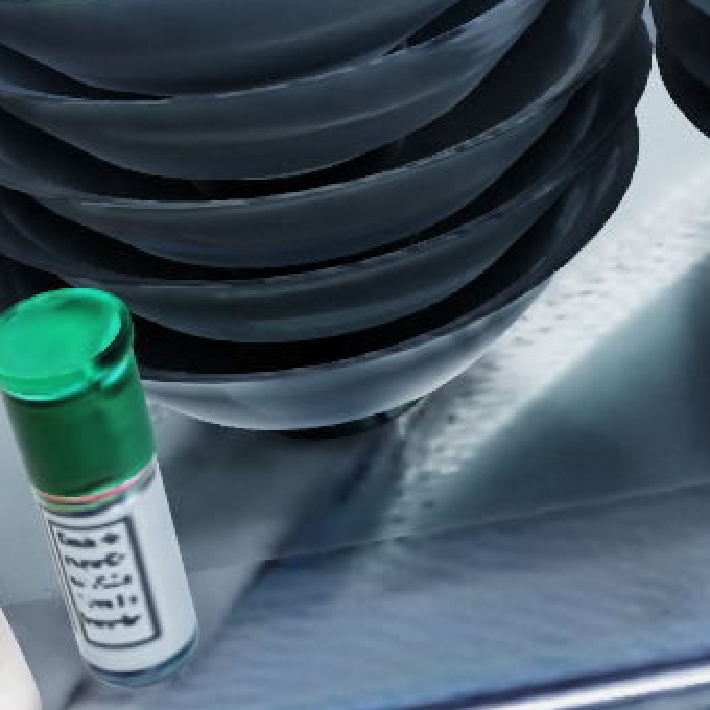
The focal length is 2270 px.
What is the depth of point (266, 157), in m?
0.468
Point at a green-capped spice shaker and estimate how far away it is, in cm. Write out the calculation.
Pixel: (128, 571)
Edges: (62, 592), (181, 562)
Apparent size = √((181 − 62)² + (592 − 562)²) = 123 px
Physical size ≈ 2.5 cm
Depth = focal length × physical size / apparent size = 2270 × 2.5 / 123 = 46.1 cm
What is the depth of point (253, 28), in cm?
44.0
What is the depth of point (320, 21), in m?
0.444
